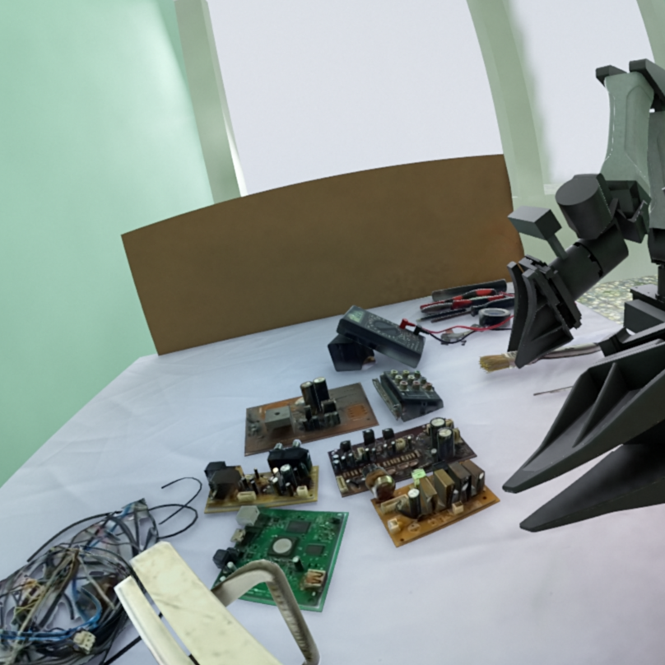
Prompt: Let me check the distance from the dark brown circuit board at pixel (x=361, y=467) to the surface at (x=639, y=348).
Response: roughly 27.7 cm

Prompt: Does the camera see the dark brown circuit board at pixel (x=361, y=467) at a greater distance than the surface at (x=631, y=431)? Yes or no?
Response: Yes.

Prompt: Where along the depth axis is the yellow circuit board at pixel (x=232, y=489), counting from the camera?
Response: Estimated at 34.8 cm.

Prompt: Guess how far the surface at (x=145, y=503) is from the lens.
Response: Roughly 35.8 cm from the viewpoint.

